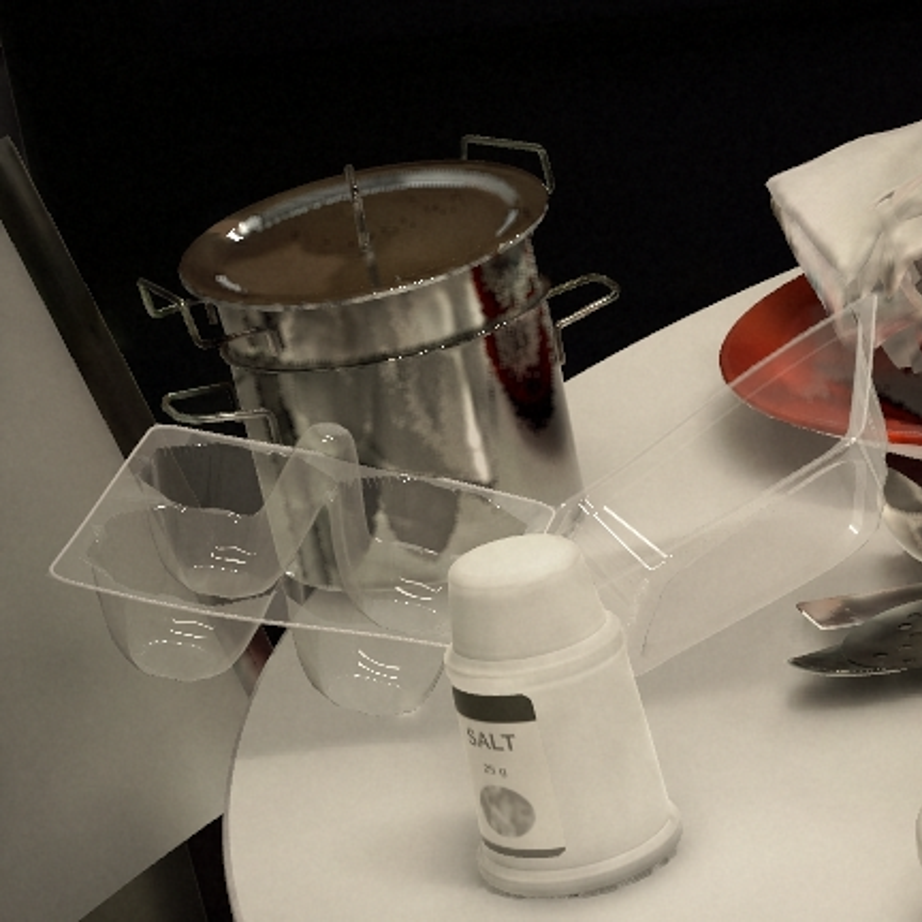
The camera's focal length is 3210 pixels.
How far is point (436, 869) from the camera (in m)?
0.712
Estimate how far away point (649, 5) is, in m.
1.514
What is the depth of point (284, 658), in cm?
85.0
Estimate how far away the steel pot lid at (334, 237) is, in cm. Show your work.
Actual span ~ 10.3 cm
Opposite edges: (179, 272), (546, 191)
Apparent span = sqrt((546 - 179)**2 + (272 - 191)**2) = 376 px
Distance = focal length * actual span / apparent span = 3210 * 10.3 / 376 = 87.9 cm
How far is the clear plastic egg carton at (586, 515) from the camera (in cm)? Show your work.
Actual span ~ 19.3 cm
Opposite edges: (100, 604), (885, 461)
Apparent span = sqrt((885 - 100)**2 + (604 - 461)**2) = 798 px
Distance = focal length * actual span / apparent span = 3210 * 19.3 / 798 = 77.6 cm
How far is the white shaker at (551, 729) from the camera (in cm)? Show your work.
Actual span ~ 7.8 cm
Opposite edges: (503, 537), (591, 889)
Apparent span = sqrt((591 - 503)**2 + (889 - 537)**2) = 363 px
Distance = focal length * actual span / apparent span = 3210 * 7.8 / 363 = 69.0 cm
